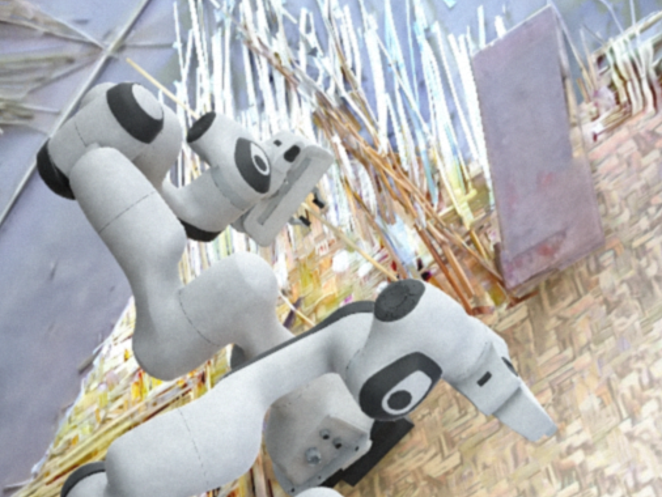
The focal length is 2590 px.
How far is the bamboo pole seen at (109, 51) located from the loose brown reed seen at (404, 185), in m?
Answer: 1.16
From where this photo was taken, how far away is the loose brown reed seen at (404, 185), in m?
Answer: 4.31
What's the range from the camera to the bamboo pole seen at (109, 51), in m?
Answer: 5.28
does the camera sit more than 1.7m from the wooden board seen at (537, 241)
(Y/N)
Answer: Y
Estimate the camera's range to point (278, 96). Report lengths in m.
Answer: 4.76
